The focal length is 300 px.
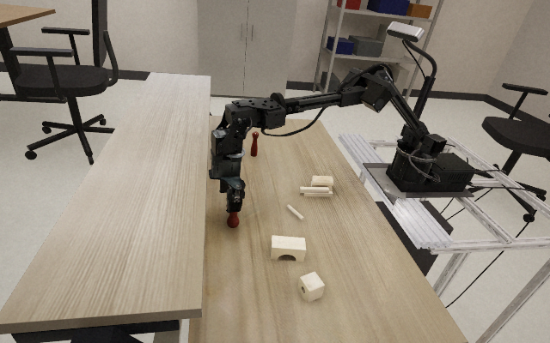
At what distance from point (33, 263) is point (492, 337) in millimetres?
1193

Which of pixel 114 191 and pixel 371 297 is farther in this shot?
pixel 371 297

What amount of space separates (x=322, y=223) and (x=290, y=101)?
270 mm

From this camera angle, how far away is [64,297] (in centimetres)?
29.9

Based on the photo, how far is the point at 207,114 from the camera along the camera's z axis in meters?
0.707

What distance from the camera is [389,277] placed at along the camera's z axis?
53.4 cm

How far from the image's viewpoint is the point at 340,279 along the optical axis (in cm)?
51.9

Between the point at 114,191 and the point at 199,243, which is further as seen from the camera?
the point at 114,191

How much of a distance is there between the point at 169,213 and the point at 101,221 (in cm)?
8.2

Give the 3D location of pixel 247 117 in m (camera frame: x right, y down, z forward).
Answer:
(-0.042, -0.082, 0.462)

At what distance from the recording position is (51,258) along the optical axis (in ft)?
1.095

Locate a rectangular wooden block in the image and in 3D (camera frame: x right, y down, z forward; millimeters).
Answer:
(293,246), at (32, 131, 528)

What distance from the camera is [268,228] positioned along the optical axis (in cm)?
60.3

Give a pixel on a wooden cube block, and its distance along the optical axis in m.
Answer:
(311, 291), 0.459 m

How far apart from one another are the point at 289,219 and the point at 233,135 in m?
0.246

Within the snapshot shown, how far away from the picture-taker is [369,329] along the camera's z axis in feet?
1.468

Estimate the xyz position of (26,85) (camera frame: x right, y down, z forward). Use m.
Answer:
(-1.377, -0.478, 1.680)

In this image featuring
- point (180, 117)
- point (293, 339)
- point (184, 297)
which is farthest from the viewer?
point (180, 117)

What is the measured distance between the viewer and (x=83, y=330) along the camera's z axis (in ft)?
0.947
